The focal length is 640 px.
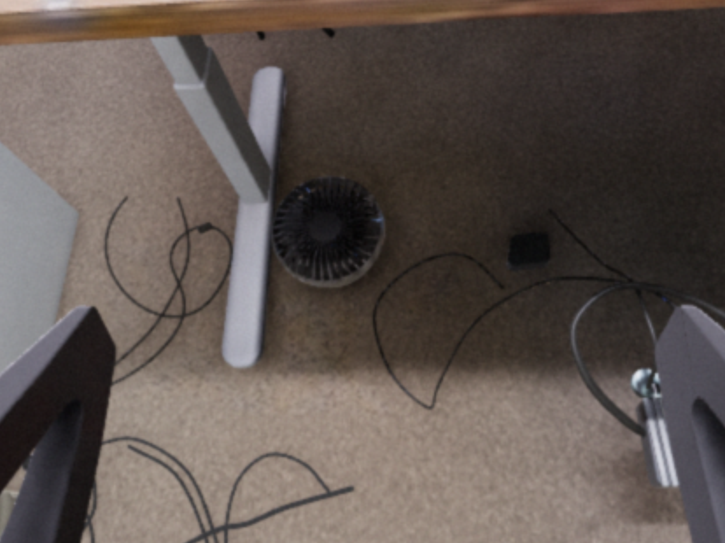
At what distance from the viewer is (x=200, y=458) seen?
3.620 feet

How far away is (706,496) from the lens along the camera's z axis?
0.103 meters

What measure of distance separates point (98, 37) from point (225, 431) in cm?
87.2

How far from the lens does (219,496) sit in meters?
1.075

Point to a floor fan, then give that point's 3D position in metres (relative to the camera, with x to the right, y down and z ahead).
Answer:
(321,254), at (-0.072, -0.031, 1.132)

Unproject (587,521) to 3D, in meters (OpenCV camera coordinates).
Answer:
(0.340, 0.374, 0.988)

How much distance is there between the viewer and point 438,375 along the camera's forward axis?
1.103 meters

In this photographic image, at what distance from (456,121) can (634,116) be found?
0.357 m

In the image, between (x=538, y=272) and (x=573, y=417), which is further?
(x=538, y=272)

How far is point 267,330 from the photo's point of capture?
1177 millimetres

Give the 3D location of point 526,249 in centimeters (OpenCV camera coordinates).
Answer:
(29.4, -4.0, 113.8)

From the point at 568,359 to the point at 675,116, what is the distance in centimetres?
55.7

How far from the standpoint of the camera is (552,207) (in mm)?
1197

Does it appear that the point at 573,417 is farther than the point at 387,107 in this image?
No

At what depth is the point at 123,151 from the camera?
1.384 meters

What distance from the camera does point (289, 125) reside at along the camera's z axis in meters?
1.354

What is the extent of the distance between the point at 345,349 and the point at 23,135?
91.0 centimetres

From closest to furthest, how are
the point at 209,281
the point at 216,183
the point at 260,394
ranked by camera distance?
the point at 260,394 → the point at 209,281 → the point at 216,183
